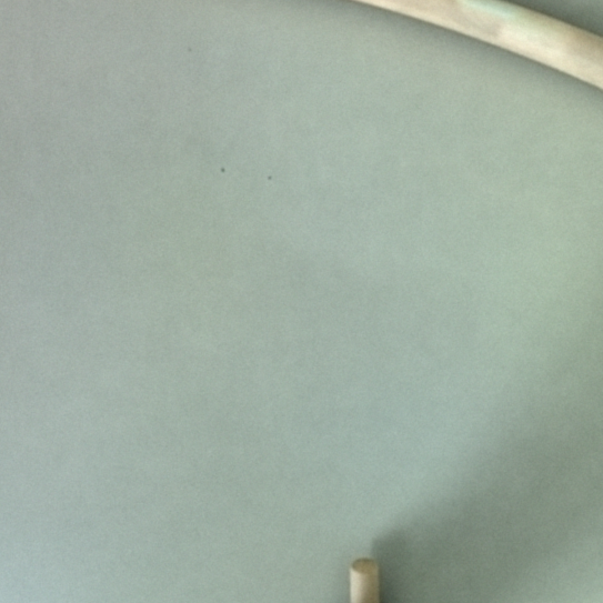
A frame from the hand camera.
Between the spot at (42, 198) and the wooden chopstick @ (475, 12), the one lying at greater depth is the spot at (42, 198).
The wooden chopstick @ (475, 12) lies at a distance from the spot at (341, 150) of about 2.7 cm.
The depth of the spot at (341, 150) is 7.7 cm.
The range from the camera to the spot at (127, 421) is 8.9 cm.
The camera sees the spot at (157, 169) at a depth of 8.2 cm.
The estimated depth of the spot at (439, 556) from the camera is 8.5 cm.
The distance between the lens and the spot at (224, 301) is 8.3 cm.
